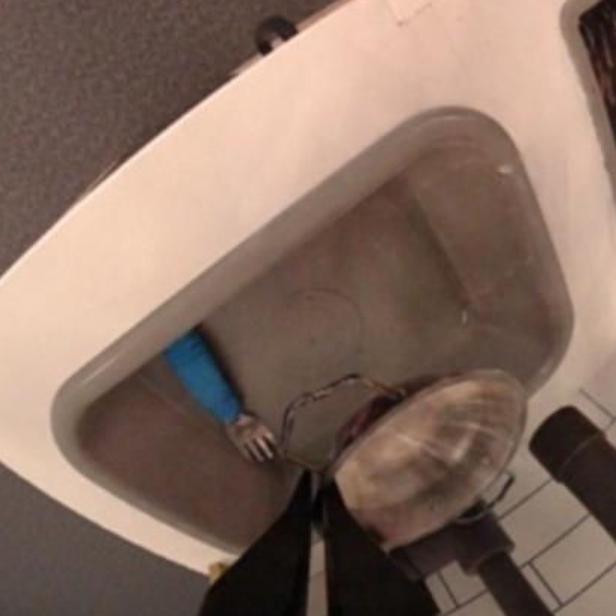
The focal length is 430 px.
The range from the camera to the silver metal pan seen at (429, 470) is 19.5 cm.
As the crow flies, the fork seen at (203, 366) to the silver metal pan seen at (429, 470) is 12.6 cm.
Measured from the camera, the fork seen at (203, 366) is 22.8 cm away.
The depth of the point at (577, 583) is 18.1 cm.
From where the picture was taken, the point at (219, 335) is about 23.9 cm away.
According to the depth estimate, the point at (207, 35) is 61.7 cm from the camera.
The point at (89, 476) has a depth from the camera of 18.0 cm.
